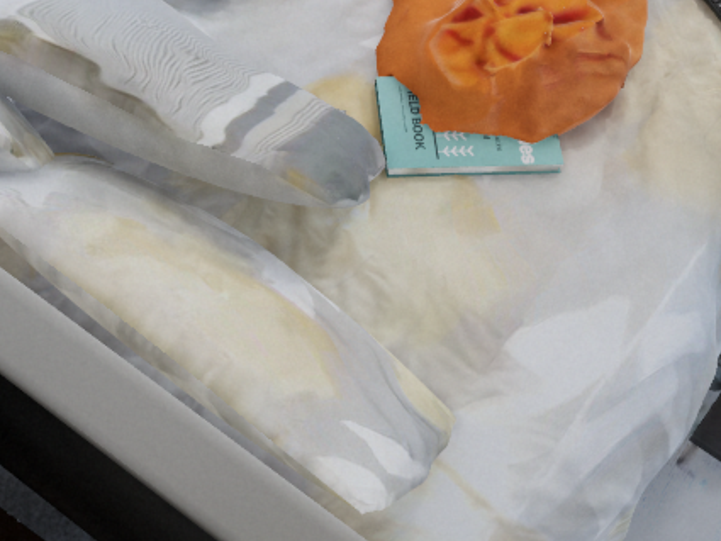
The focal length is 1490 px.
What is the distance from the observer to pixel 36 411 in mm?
2071

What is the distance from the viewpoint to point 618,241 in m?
1.995

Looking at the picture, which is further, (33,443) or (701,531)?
(701,531)

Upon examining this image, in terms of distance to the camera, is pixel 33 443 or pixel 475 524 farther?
pixel 33 443

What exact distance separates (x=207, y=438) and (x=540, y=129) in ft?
3.275

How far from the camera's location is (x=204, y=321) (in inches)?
64.40

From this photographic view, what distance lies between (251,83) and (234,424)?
50.2 centimetres

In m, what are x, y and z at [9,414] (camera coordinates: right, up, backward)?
(-0.521, -0.215, -2.192)

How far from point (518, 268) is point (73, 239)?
60.4 cm

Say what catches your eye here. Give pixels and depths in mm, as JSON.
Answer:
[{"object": "floral pillow", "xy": [321, 419], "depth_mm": 1589}, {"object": "grey striped pillow", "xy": [83, 80], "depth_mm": 1768}, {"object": "orange cloth", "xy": [447, 36], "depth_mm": 2036}, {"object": "teal book", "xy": [421, 146], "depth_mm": 2035}]

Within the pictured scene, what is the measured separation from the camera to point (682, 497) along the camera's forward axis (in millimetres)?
2592

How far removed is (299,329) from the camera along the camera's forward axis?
5.502 feet

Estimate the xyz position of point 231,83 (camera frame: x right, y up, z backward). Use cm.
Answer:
(-16.2, 23.5, -187.0)

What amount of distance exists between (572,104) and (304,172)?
0.473 m

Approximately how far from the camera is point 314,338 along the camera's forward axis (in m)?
1.680

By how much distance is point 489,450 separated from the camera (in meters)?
1.882

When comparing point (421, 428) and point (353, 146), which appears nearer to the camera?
point (421, 428)

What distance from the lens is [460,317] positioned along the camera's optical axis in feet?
6.331
